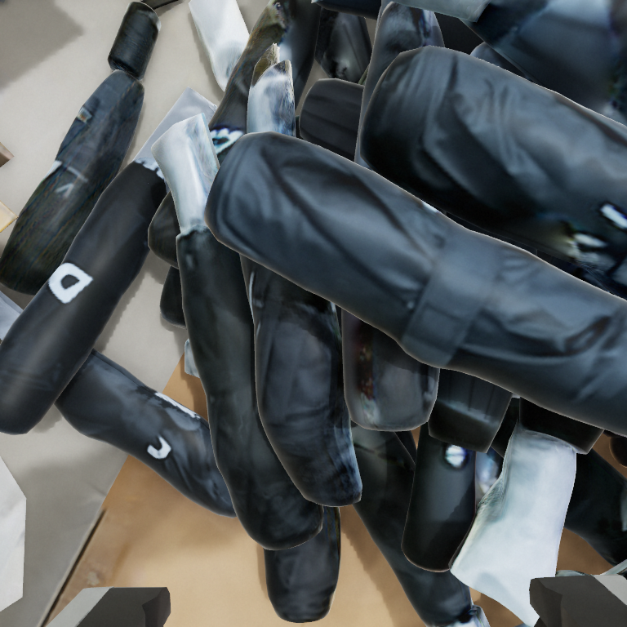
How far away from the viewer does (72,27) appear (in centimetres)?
42.3

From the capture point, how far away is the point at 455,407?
21.8 cm

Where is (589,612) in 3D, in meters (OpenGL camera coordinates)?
(0.041, -0.045, -0.065)

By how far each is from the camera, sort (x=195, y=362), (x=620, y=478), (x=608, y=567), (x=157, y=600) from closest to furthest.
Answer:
(x=157, y=600) < (x=195, y=362) < (x=620, y=478) < (x=608, y=567)

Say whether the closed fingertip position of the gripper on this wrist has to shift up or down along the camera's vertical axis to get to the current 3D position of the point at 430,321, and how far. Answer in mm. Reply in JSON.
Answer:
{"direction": "up", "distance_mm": 53}

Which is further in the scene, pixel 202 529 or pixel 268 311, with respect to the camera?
pixel 202 529

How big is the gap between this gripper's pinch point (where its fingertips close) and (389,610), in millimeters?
352

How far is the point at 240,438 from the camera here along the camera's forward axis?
0.884 feet

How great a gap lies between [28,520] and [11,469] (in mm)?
45

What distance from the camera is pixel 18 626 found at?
35.2cm

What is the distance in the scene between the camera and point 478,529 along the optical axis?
21.1 centimetres

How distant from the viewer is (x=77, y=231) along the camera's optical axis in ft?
1.200

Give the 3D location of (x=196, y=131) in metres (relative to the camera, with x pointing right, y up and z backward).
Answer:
(-0.075, 0.117, -0.276)

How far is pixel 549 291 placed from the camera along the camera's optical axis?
0.158 meters

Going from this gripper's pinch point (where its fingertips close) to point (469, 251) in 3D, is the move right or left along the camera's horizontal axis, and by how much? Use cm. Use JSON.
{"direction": "right", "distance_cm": 5.2}

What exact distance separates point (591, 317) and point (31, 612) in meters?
0.457

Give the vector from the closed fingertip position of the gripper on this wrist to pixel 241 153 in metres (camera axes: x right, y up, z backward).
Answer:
(-0.034, 0.117, -0.085)

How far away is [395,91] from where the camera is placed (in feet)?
0.573

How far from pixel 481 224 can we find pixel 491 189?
0.075ft

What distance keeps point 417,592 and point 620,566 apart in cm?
13.7

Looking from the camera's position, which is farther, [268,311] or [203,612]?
[203,612]

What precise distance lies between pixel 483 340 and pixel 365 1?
0.931ft

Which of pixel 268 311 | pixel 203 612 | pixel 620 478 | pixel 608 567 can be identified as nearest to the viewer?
pixel 268 311

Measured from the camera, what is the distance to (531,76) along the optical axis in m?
0.209

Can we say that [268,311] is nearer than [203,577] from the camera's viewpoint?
Yes

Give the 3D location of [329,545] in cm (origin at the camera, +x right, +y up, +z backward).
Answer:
(1.2, -17.7, -32.8)

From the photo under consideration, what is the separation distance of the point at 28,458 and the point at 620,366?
42.7 cm
